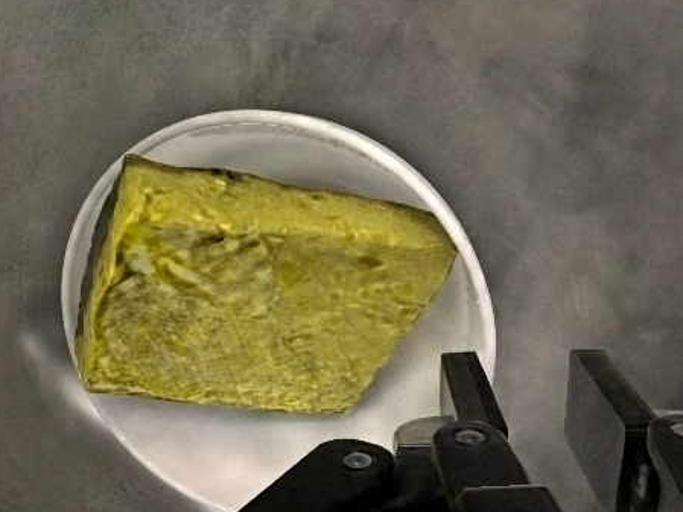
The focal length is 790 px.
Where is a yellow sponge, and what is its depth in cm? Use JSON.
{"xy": [212, 240], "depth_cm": 17.6}
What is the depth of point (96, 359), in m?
0.204
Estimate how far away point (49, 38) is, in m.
0.182
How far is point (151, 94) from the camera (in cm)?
23.0
